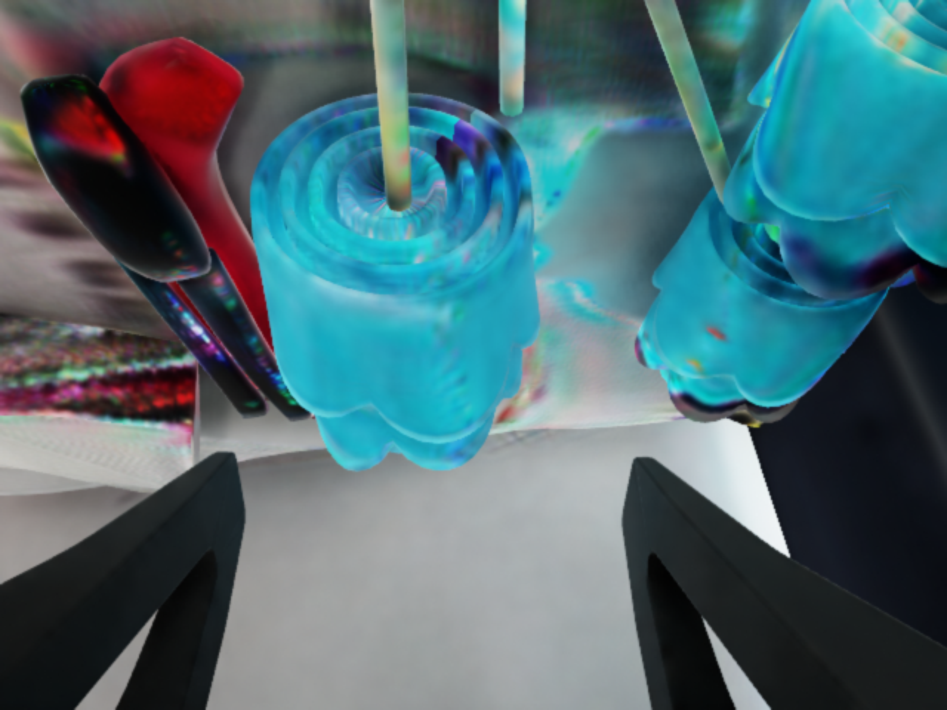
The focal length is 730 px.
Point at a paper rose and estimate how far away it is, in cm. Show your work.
Pixel: (418, 373)
Edges: (254, 244), (533, 228)
Apparent size = √((533 - 254)² + (244 - 228)²) = 279 px
Physical size ≈ 4.3 cm
Depth = focal length · physical size / apparent size = 730 · 4.3 / 279 = 11.3 cm
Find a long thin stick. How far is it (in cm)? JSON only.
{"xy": [512, 82], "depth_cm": 12.2}
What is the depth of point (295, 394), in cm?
13.5
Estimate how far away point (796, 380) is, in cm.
16.7
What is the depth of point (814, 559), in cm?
25.7
